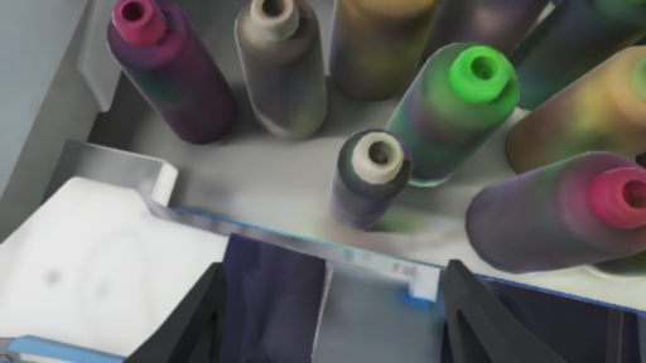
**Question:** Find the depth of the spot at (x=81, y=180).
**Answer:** The estimated depth of the spot at (x=81, y=180) from the camera is 8.9 in.

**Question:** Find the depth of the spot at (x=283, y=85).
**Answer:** The estimated depth of the spot at (x=283, y=85) from the camera is 9.2 in.

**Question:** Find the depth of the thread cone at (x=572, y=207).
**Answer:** The estimated depth of the thread cone at (x=572, y=207) from the camera is 7.5 in.

